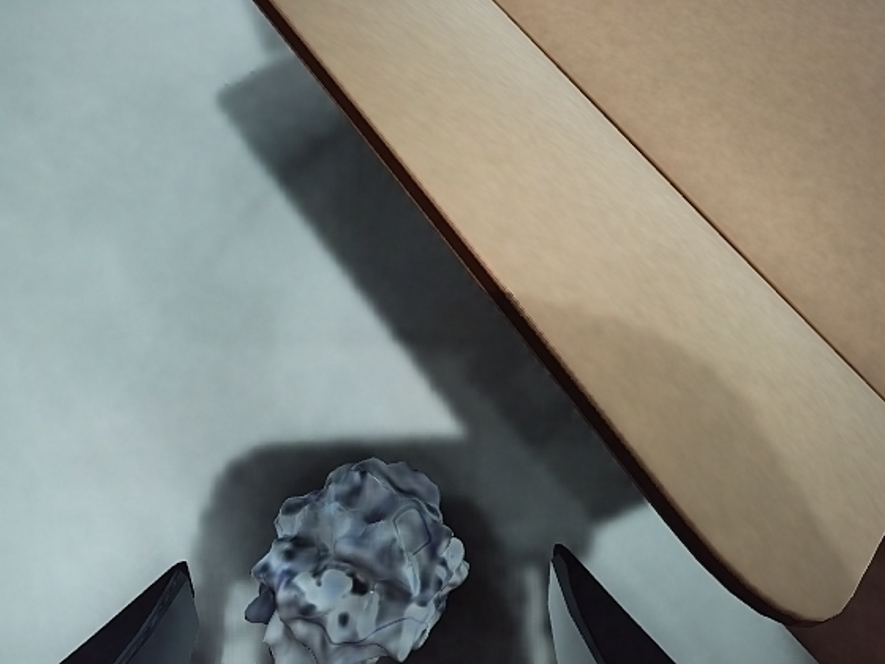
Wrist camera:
side-to-side offset of the surface at <364, 215> from fingertips
Report lengths in m. Answer: left 0.007
What about the surface at <87, 130>, within 0.33 m of the jaw tips? Answer: Yes.
in gripper-cam coordinates, is the surface at <364, 215> an up move or a down move? Answer: up
